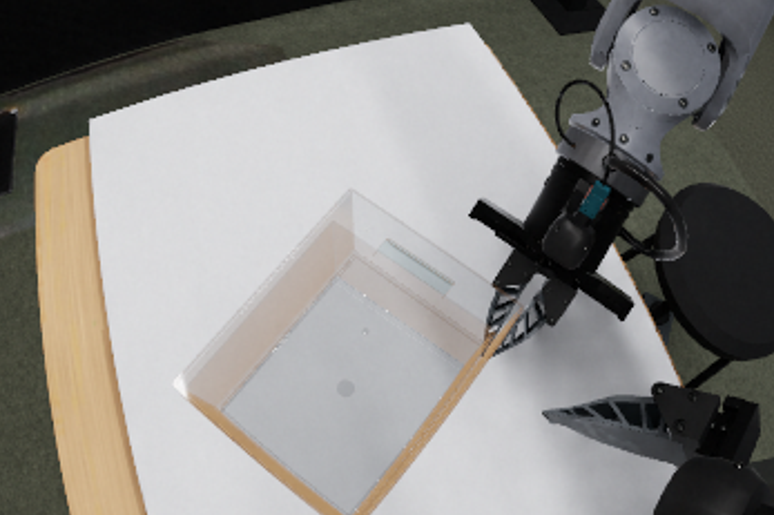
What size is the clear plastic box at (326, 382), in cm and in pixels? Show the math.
Real size: about 18.9 cm
Edges: (259, 463), (439, 247)
Apparent size = sqrt((439 - 259)^2 + (463 - 247)^2) = 281 px
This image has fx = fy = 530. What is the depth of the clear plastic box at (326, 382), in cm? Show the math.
Depth = focal length * real size / apparent size = 530 * 18.9 / 281 = 35.6 cm
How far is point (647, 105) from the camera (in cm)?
29.3
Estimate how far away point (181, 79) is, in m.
1.547
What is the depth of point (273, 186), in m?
0.536
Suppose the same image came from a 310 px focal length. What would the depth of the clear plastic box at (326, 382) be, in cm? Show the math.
Depth = focal length * real size / apparent size = 310 * 18.9 / 281 = 20.9 cm
